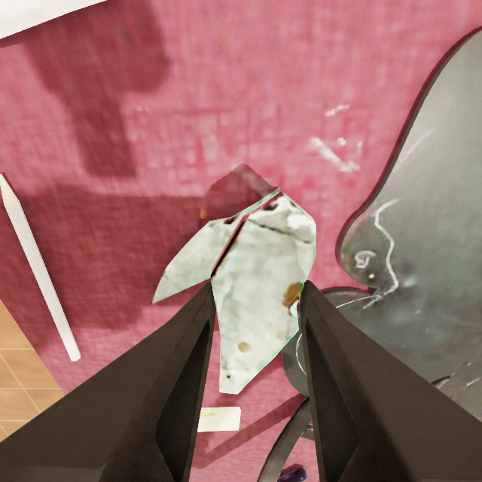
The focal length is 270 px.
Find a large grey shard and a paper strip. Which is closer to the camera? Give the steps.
Large grey shard: at (276, 228), depth ≈ 9.5 cm
Paper strip: at (216, 419), depth ≈ 21.9 cm
Depths: 9.5 < 21.9
Closer to the camera: large grey shard
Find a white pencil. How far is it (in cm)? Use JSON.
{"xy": [21, 227], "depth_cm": 13.6}
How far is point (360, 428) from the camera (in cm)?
5.2
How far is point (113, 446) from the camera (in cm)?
4.1
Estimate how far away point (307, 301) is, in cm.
9.6
